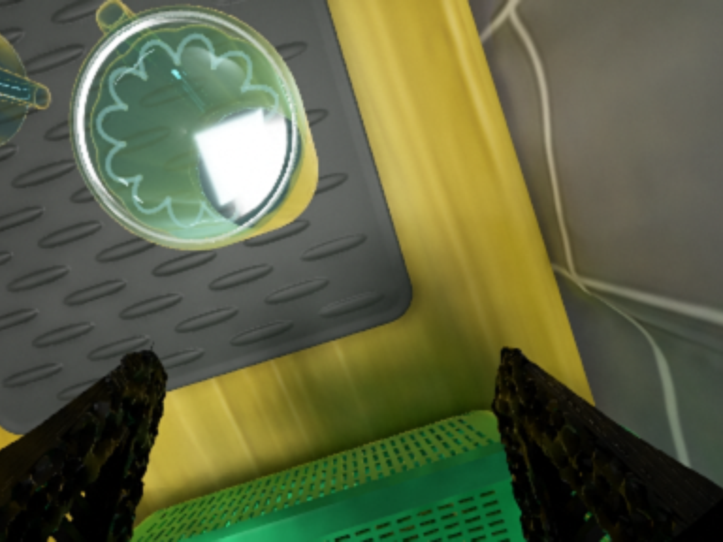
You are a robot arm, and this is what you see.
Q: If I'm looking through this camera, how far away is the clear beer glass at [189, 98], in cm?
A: About 11.9 cm
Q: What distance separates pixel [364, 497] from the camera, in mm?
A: About 189 mm
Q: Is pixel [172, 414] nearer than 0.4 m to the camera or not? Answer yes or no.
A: Yes
